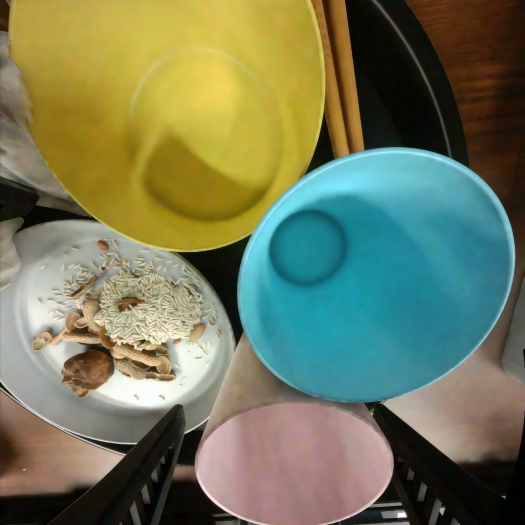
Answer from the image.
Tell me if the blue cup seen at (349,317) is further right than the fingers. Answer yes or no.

Yes.

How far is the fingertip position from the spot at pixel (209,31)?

Straight-line range from the fingertips to the spot at pixel (209,31): 196 mm.

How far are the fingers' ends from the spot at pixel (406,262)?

The spot at pixel (406,262) sits 94 mm from the gripper's fingertips.

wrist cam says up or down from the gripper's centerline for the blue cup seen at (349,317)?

In this camera frame, the fingers aim at the blue cup seen at (349,317) once they move up.

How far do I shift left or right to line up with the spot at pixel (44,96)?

The TCP must translate sideways to align with the spot at pixel (44,96), by 99 mm left.

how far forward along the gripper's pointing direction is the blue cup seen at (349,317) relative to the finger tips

Along the gripper's pointing direction, the blue cup seen at (349,317) lies ahead of the fingertips by 17 mm.

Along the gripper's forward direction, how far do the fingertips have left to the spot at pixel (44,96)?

Along where the gripper points, the separation between its tips and the spot at pixel (44,96) is 23 mm.

